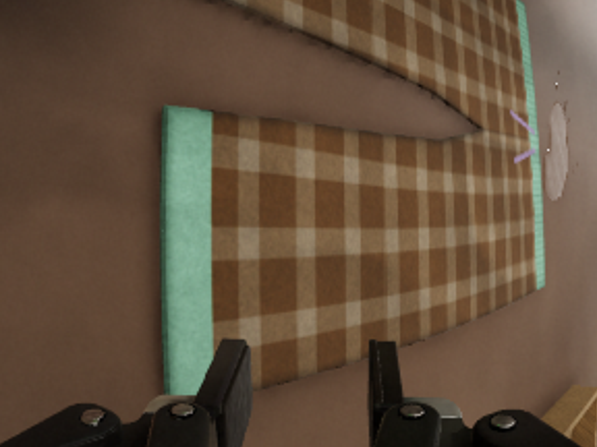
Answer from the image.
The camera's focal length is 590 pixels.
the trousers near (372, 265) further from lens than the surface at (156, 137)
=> Yes.
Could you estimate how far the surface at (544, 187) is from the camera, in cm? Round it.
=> 62 cm.
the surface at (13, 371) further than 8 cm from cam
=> Yes.
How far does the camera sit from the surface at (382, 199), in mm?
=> 350 mm.
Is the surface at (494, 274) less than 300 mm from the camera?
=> No.
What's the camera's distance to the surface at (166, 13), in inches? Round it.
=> 9 in.
